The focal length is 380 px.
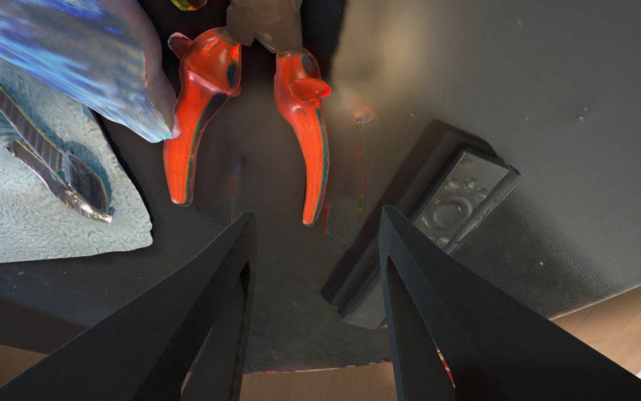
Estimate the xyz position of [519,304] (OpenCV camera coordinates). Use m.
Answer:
(0.031, 0.017, 0.061)

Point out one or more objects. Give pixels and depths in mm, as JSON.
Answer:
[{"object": "orange handled pliers", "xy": [199, 70], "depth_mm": 170}, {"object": "black remote control", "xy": [457, 190], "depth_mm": 221}]

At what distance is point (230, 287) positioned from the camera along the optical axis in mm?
87

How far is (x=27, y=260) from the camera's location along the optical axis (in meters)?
0.254

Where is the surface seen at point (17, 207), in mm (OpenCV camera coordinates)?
(-175, 4, 222)

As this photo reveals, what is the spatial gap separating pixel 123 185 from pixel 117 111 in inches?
2.34

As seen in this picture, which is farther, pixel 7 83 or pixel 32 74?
pixel 7 83

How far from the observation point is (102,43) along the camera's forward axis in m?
0.151

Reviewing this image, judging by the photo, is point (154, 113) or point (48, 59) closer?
point (48, 59)

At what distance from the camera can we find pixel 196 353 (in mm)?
67

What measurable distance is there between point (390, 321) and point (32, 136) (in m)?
0.197

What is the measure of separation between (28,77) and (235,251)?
16.2 cm

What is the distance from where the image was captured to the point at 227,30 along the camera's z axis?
16.3 centimetres

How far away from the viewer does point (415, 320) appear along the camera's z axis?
9.7 cm

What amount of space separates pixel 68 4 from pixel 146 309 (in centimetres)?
13.0

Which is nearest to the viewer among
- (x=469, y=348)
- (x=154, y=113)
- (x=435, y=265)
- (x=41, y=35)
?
(x=469, y=348)

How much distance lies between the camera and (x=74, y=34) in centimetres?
14.4

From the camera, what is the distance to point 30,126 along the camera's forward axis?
0.620 ft
